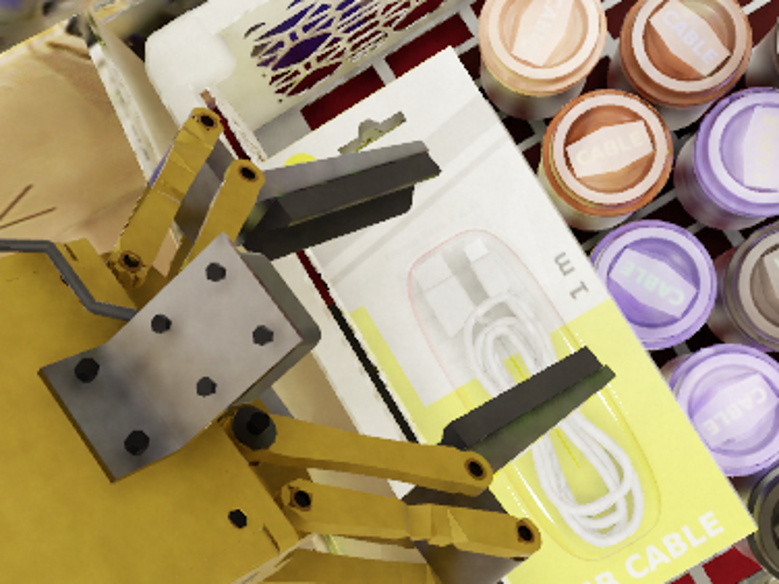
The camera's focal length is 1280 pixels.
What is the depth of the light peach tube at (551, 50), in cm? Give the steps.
Real span: about 5.0 cm
Opposite edges: (480, 15), (591, 70)
Span in the image = sqrt((591 - 480)^2 + (70 - 15)^2) = 124 px
Distance from the camera = focal length * real span / span in the image = 1280 * 5.0 / 124 = 51.6 cm
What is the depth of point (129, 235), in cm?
29.4
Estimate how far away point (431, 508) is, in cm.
28.7
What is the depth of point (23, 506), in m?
0.233
